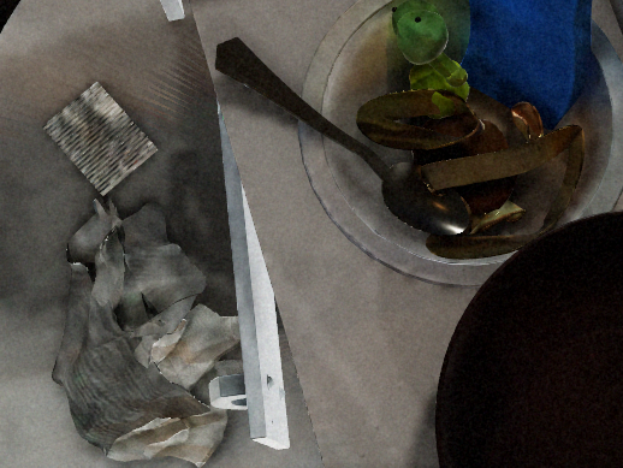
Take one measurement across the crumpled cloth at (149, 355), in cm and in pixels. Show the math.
Real size ≈ 19.4 cm
Edges: (138, 459), (164, 222)
Apparent size = √((164 - 138)² + (459 - 222)²) = 238 px
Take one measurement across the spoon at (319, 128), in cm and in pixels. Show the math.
Real size ≈ 15.0 cm
Edges: (216, 56), (464, 230)
Apparent size = √((464 - 216)² + (230 - 56)²) = 303 px
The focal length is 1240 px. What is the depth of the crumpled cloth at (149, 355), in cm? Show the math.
Distance = focal length · real size / apparent size = 1240 · 19.4 / 238 = 101.1 cm
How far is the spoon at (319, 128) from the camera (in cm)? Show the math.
Distance = focal length · real size / apparent size = 1240 · 15.0 / 303 = 61.4 cm
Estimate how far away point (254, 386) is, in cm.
66.6
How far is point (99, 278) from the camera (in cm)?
97.9
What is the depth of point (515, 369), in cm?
54.3
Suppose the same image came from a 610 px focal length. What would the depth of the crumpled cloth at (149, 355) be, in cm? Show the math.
Distance = focal length · real size / apparent size = 610 · 19.4 / 238 = 49.7 cm
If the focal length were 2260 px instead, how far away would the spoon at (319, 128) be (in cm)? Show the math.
Distance = focal length · real size / apparent size = 2260 · 15.0 / 303 = 111.9 cm
